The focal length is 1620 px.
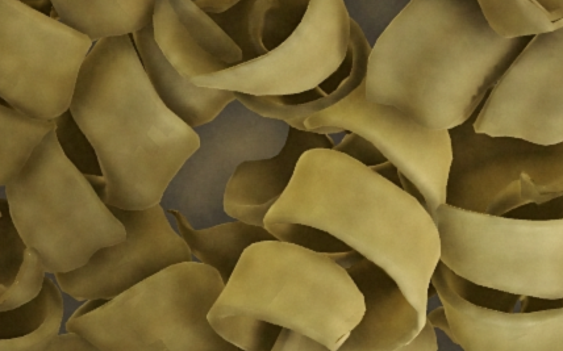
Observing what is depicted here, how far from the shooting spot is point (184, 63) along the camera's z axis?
6.74 inches

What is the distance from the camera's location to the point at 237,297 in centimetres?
16.5

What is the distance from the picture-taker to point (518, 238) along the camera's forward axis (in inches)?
6.88

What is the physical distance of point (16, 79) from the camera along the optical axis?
17.1 centimetres

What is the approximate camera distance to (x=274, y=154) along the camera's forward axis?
0.659ft

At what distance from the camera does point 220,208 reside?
0.203m

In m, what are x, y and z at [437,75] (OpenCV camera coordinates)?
(0.016, -0.010, 0.169)

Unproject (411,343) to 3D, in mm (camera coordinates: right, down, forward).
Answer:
(15, 19, 186)

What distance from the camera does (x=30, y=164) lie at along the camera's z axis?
0.595 feet

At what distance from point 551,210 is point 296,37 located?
42 millimetres

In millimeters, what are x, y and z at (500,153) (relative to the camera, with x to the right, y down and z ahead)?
(25, -3, 192)

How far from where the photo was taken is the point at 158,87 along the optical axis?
18.0 centimetres

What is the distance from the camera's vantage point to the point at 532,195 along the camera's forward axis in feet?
0.599
